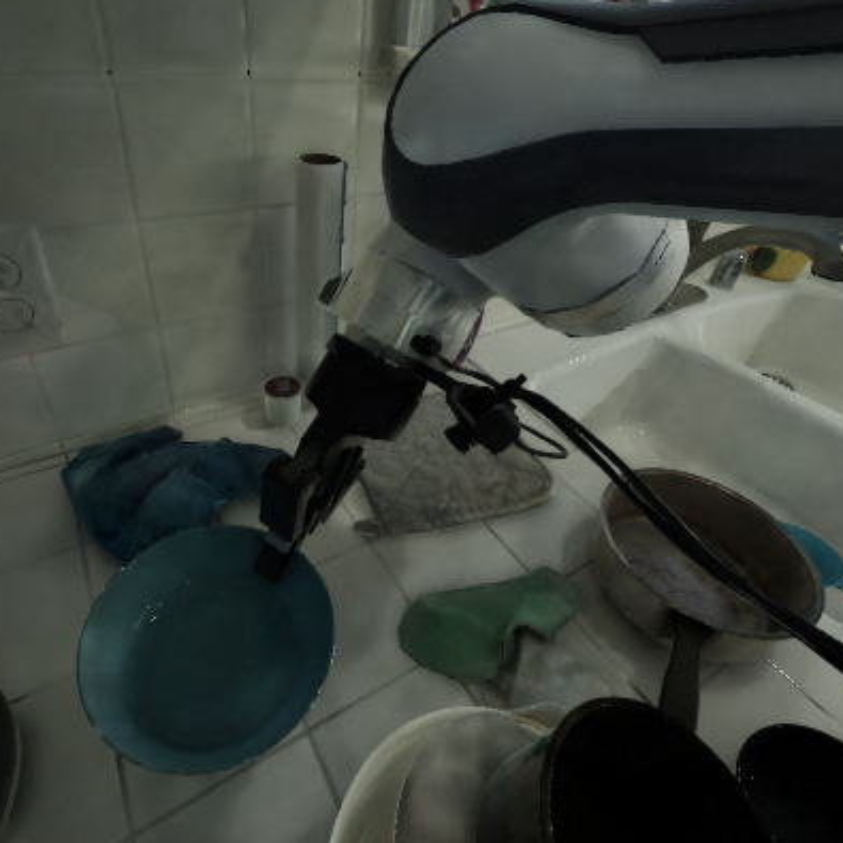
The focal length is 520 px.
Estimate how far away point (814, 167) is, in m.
0.129
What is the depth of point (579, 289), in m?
0.238
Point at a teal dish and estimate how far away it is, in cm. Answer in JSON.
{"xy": [223, 694], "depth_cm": 31.5}
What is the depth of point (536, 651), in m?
0.384
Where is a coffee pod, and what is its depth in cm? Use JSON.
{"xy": [278, 400], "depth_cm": 56.5}
